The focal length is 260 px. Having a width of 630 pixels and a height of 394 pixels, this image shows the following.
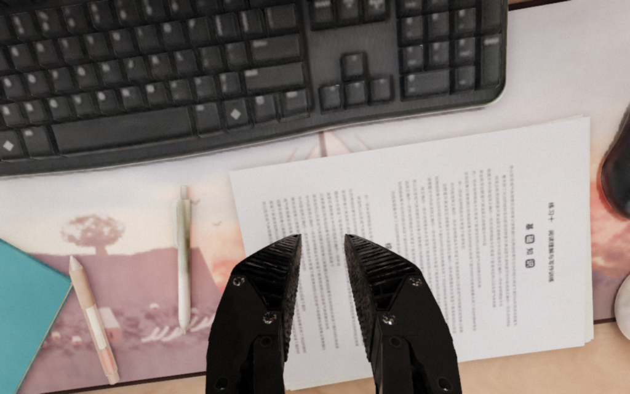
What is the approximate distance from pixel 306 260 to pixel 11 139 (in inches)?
10.09

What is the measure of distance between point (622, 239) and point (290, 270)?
1.048ft

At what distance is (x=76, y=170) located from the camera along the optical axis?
0.729 feet

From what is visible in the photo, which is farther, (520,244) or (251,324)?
(520,244)

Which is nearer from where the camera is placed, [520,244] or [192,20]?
[192,20]

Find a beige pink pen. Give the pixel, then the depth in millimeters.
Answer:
(111, 370), 253 millimeters

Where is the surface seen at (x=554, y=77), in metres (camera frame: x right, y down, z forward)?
(0.200, -0.100, 0.218)

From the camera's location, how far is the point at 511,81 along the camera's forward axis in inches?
8.60

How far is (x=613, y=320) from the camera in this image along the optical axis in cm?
25.3

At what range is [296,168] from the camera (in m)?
0.22

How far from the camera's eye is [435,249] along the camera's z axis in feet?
0.76

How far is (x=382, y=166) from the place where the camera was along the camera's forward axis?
22.1 centimetres

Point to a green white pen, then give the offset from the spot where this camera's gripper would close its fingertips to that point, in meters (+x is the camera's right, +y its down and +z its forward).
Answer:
[184, 239], offset (-0.121, 0.011, 0.069)

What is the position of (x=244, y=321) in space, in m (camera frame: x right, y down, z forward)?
(-0.025, 0.043, 0.091)

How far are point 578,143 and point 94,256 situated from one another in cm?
43.9

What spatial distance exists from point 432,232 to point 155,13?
0.28 meters

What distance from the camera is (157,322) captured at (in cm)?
25.7

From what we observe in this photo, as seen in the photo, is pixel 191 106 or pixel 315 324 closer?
pixel 191 106

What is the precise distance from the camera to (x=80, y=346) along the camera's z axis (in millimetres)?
262
